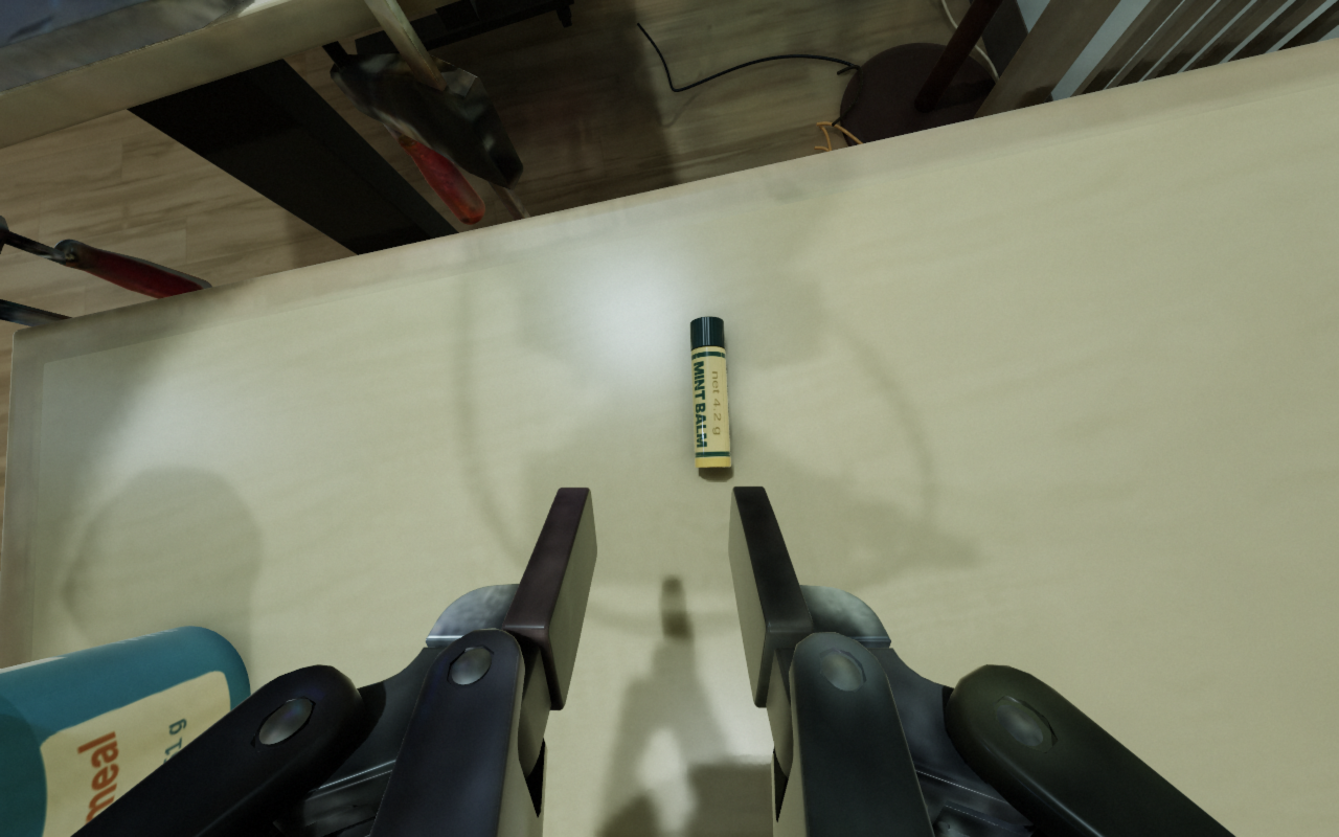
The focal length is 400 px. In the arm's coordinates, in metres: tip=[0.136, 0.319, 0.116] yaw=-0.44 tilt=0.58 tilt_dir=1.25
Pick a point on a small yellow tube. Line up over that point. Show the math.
Small yellow tube: pixel (712, 368)
Where the gripper would land: (679, 495)
Gap right in the image ≈ 0.014 m
Gap up in the image ≈ 0.056 m
Image right, in the arm's axes = (cos(yaw), sin(yaw)) = (cos(-0.44), sin(-0.44)) = (0.905, -0.426)
Image up, in the arm's axes = (-sin(yaw), cos(yaw)) = (0.426, 0.905)
Move = gap right × image right + gap up × image up = 0.014 × (0.905, -0.426) + 0.056 × (0.426, 0.905) = (0.037, 0.045) m
New position = tip + move = (0.136, 0.319) + (0.037, 0.045) = (0.173, 0.364) m
Length of the move = √(0.037² + 0.045²) = 0.058 m
Already lined up (within 0.02 m)? 0.058 ≥ 0.02, so no
